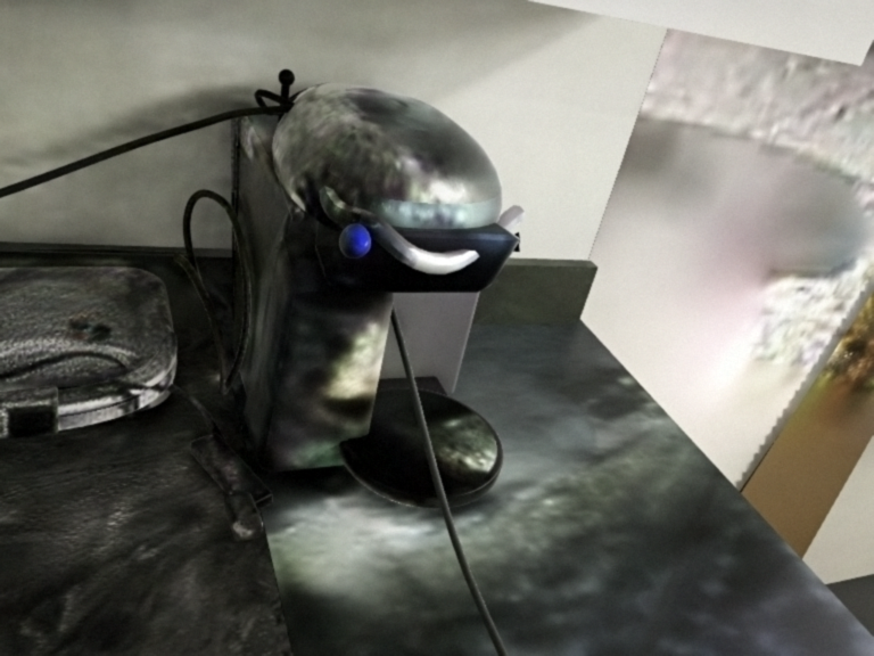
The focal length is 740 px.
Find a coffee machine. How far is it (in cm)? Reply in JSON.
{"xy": [329, 336], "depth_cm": 64.2}
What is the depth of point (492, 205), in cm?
64.3
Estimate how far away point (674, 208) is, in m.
1.085
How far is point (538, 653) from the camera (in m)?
0.597
